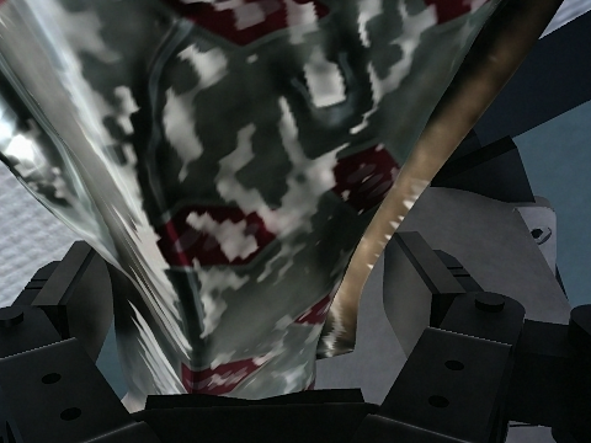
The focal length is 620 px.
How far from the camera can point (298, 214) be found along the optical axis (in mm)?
101

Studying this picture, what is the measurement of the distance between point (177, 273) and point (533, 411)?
66 mm

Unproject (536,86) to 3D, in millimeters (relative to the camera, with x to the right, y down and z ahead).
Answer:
(383, -215, 1018)

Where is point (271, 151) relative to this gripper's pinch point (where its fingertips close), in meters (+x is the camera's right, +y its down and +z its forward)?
(0.008, -0.023, -0.063)

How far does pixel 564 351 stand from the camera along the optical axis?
4.25 inches

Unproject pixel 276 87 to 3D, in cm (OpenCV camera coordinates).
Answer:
(-0.3, -1.8, 8.6)

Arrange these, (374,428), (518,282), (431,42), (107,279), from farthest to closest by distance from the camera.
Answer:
1. (518,282)
2. (107,279)
3. (431,42)
4. (374,428)

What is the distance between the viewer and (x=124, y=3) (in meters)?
0.068

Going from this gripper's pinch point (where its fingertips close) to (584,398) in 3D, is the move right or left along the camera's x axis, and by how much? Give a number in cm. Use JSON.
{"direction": "right", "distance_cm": 6.0}

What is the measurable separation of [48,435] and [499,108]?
3.455 feet

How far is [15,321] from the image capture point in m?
0.103

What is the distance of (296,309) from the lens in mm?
119

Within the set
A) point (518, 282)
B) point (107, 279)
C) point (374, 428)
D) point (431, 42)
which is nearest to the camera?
point (374, 428)

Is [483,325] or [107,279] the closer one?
[483,325]

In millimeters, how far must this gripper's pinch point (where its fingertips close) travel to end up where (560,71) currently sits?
984

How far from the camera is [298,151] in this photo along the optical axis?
93mm

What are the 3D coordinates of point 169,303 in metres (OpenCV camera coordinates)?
(-0.021, 0.013, 0.101)

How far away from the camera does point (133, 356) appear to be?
0.136m

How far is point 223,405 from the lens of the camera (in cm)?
8.7

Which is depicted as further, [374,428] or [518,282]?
[518,282]

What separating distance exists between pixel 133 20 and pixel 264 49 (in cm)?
1.8

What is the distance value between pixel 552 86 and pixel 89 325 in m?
1.029

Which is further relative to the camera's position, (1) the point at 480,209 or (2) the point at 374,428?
(1) the point at 480,209

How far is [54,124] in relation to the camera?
90 millimetres

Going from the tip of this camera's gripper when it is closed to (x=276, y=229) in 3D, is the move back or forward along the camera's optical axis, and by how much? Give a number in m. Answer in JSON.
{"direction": "back", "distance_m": 0.054}

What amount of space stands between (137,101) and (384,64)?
3.5cm

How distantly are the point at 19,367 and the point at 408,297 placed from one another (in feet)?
0.268
